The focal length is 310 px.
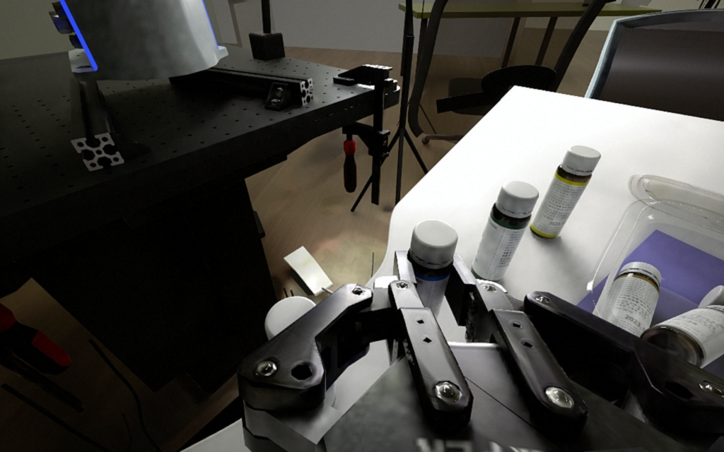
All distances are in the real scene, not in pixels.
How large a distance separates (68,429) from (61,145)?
19.57 inches

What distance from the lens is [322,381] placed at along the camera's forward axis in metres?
0.08

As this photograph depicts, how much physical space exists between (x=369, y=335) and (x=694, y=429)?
0.09 m

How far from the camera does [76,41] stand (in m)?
0.35

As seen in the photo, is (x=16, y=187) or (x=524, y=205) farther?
(x=16, y=187)

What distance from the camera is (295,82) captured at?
41.5cm

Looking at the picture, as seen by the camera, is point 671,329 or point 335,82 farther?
point 335,82

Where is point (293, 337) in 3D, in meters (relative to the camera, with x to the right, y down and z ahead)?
(-0.021, 0.034, 0.094)

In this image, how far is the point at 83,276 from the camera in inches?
15.42

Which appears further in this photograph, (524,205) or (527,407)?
(524,205)

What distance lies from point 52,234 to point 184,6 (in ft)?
0.93

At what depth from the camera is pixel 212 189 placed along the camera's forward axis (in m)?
0.36

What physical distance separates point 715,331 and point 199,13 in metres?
0.55

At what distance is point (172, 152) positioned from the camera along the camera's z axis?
1.052 ft

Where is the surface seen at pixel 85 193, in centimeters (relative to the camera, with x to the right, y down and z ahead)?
(-24.1, -2.8, 27.0)

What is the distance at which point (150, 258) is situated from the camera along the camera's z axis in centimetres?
44.7

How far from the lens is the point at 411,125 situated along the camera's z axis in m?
1.48
